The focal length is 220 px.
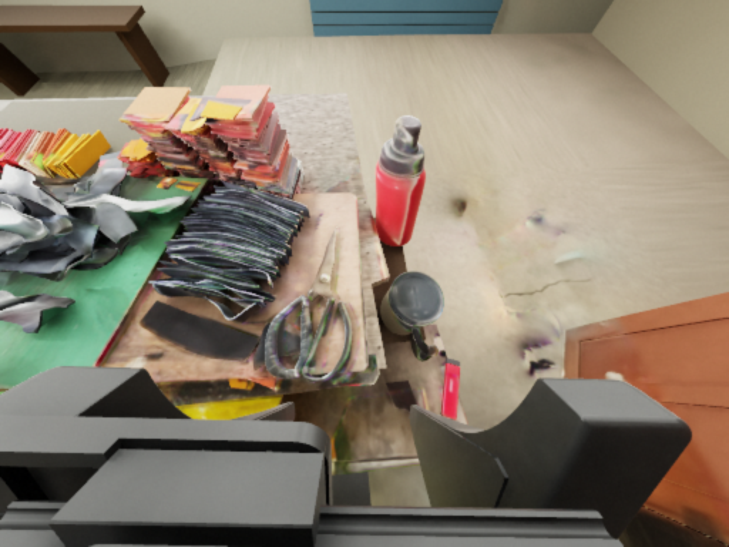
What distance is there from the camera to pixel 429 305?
364 millimetres

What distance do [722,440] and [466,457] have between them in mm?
956

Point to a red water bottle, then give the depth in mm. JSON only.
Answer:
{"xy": [405, 198], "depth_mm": 385}

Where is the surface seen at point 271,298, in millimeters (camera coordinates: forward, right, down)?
(316, -133, 35)

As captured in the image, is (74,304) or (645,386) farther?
(645,386)

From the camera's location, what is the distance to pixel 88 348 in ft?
0.938

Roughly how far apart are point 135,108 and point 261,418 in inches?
20.17

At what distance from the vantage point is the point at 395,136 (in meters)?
0.327

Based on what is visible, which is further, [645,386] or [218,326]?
[645,386]

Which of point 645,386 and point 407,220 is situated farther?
point 645,386

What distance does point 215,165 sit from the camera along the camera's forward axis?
38.8cm

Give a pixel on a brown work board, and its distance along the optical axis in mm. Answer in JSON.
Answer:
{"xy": [161, 368], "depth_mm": 284}

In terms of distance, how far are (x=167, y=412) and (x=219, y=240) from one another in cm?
35.6

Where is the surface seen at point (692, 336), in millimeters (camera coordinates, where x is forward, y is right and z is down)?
(627, 929, 179)

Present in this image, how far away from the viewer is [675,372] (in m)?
0.632

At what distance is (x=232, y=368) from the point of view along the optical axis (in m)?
0.285

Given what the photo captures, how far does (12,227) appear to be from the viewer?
30.2cm

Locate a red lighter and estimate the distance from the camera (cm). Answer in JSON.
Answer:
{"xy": [452, 363], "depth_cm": 42.6}

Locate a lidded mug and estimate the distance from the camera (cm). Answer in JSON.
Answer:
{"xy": [415, 291], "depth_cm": 37.3}

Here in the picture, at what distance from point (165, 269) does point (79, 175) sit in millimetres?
415

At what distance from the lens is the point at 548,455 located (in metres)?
0.044
